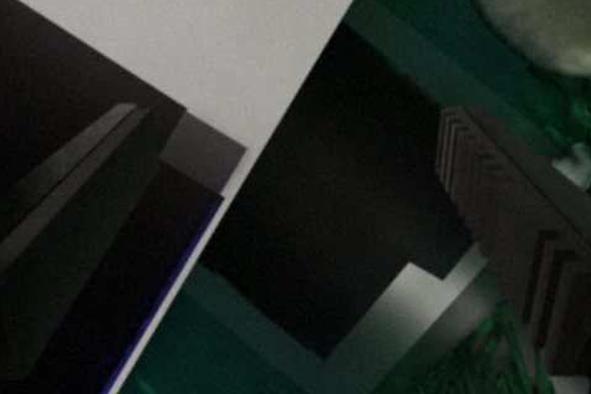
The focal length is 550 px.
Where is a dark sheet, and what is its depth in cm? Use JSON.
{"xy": [358, 198], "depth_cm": 18.9}
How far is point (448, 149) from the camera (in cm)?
9.4
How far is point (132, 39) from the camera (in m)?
0.19
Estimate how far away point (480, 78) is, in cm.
18.7
